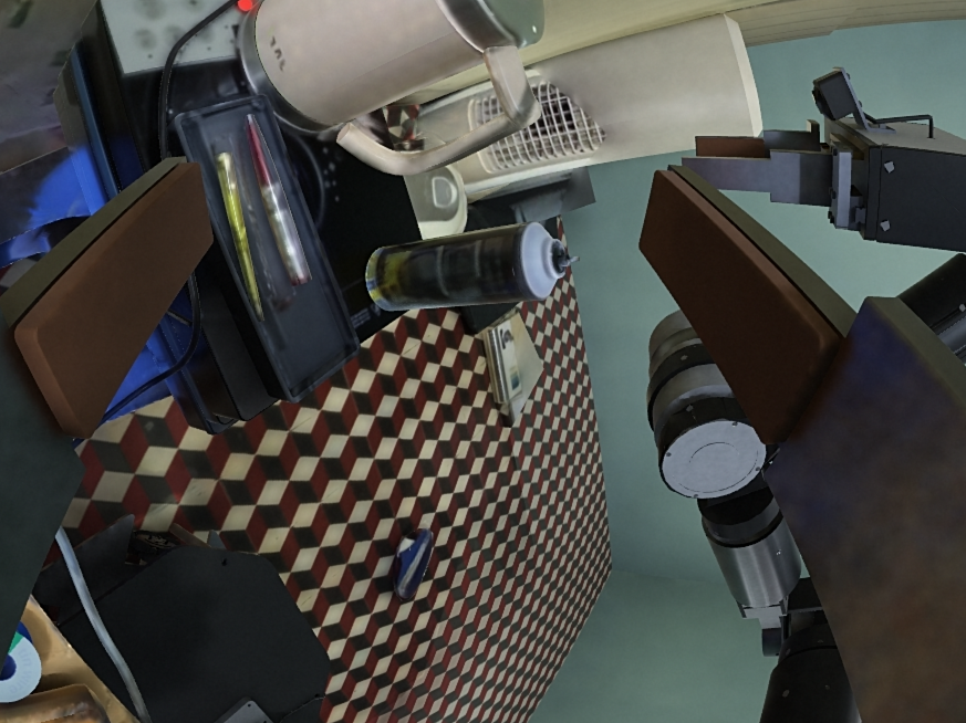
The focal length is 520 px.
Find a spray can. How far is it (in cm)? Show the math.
Pixel: (446, 263)
Opposite edges: (469, 232), (475, 304)
Apparent size = sqrt((475 - 469)**2 + (304 - 232)**2) = 72 px
Physical size ~ 6.7 cm
Distance = focal length * physical size / apparent size = 520 * 6.7 / 72 = 48.4 cm
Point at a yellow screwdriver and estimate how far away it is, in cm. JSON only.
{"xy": [224, 159], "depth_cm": 36.9}
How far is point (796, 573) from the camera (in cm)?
36.7
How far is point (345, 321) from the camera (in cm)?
46.6
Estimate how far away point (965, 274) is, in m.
0.177
